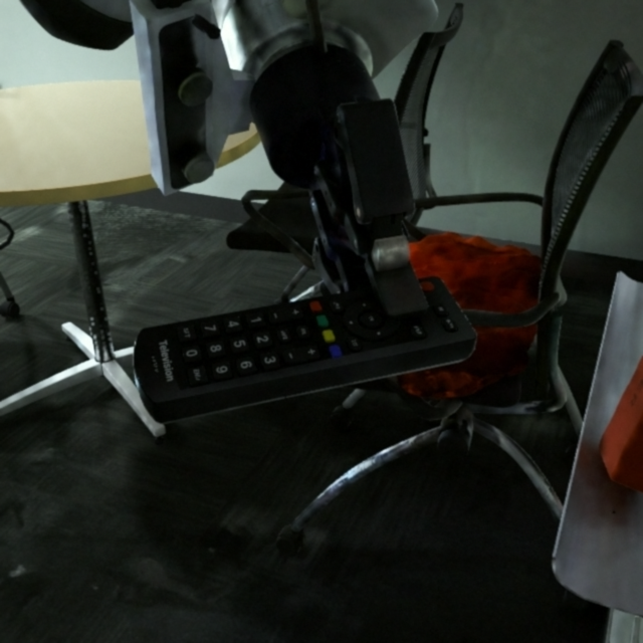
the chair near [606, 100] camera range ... 1.2 m
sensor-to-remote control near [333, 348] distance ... 0.4 m
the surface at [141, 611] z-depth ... 1.4 m
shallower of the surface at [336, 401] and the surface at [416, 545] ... the surface at [416, 545]
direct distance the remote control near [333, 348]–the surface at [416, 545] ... 1.3 m
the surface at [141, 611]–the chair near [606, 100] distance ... 1.2 m
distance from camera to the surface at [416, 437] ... 1.3 m
